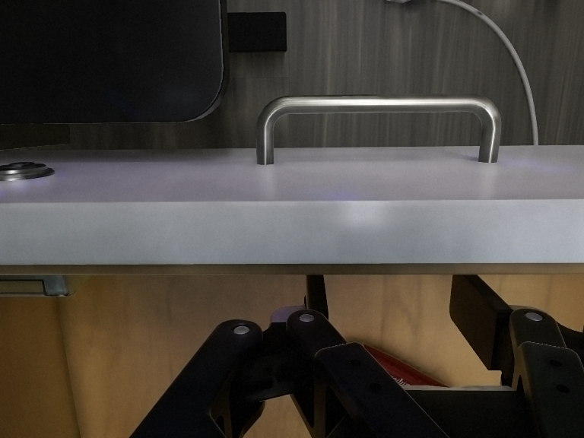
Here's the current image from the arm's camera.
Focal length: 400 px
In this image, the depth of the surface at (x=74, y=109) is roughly 17 centimeters.
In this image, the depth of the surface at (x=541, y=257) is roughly 11 centimeters.
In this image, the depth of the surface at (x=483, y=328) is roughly 14 centimeters.
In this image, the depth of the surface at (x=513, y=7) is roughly 83 centimeters.
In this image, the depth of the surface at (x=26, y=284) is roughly 15 centimeters.
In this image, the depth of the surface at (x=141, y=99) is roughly 17 centimeters.
